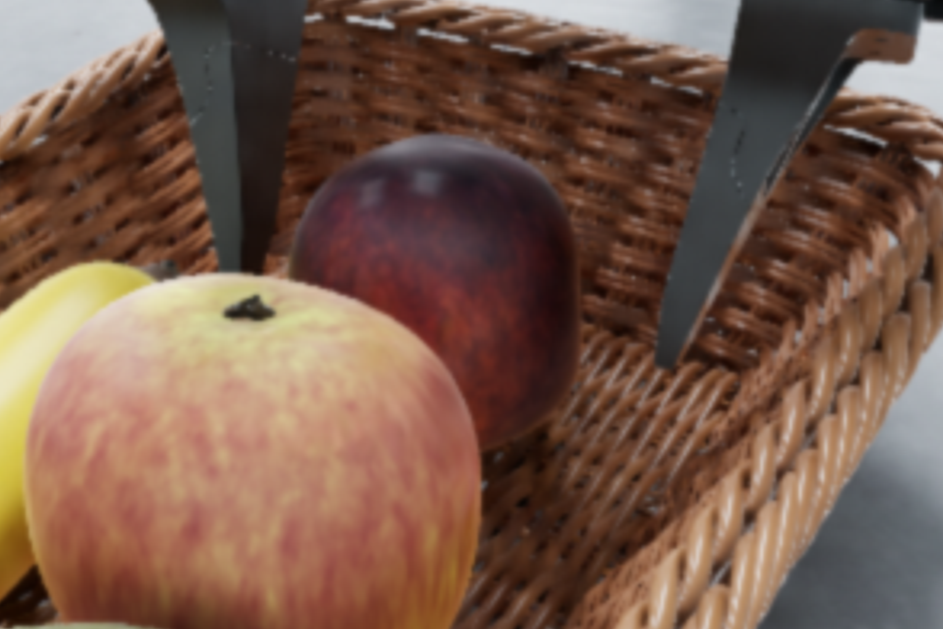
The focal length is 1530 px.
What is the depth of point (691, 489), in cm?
28.6
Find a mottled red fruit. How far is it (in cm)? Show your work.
Position in the image: (328, 531)
Opposite edges: (38, 394), (471, 565)
Span in the image = √((471 - 38)² + (565 - 394)²) = 466 px
Physical span ≈ 7.0 cm
Depth = focal length · physical span / span in the image = 1530 · 7.0 / 466 = 23.0 cm
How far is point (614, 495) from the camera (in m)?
0.309
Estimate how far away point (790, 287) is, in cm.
33.7
